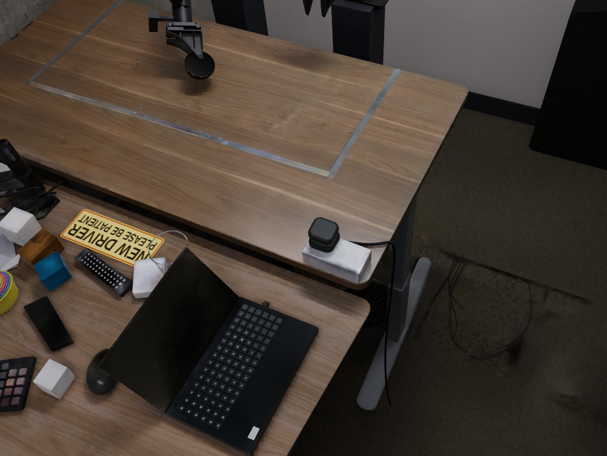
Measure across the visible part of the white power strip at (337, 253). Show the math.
Actual size ~ 8.0 cm
Edge pixels: (330, 272), (343, 239)
Size in the image = sqrt((343 - 330)**2 + (272 - 239)**2) = 35 px
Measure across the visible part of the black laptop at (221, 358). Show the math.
Actual size ~ 34.4 cm
Edge pixels: (139, 308), (283, 396)
Size in the image = sqrt((283 - 139)**2 + (396 - 308)**2) = 169 px
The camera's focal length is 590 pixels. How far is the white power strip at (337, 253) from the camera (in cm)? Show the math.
Depth = focal length * actual size / size in the image = 590 * 8.0 / 35 = 134.9 cm
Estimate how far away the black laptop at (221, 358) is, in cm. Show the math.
Depth = focal length * actual size / size in the image = 590 * 34.4 / 169 = 120.1 cm
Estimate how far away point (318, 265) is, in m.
1.340
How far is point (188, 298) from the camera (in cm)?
126.8
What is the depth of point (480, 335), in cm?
217.8
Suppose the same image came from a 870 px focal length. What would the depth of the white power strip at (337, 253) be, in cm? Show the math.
Depth = focal length * actual size / size in the image = 870 * 8.0 / 35 = 198.9 cm
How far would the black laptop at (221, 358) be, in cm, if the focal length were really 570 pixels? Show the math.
Depth = focal length * actual size / size in the image = 570 * 34.4 / 169 = 116.0 cm
